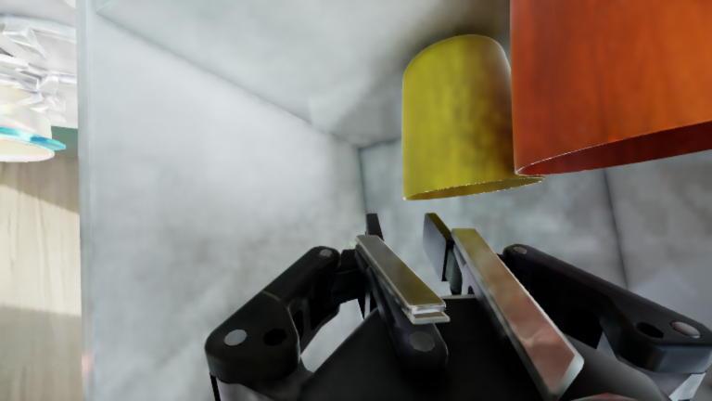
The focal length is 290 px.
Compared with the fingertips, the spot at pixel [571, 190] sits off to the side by 18 cm to the right.
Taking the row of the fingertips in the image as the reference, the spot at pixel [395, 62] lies above it.
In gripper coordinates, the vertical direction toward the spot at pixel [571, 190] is down.
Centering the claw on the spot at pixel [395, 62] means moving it 0 cm to the left and 9 cm up.
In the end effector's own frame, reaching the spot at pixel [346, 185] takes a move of 3 cm to the left, 2 cm down and 15 cm forward.
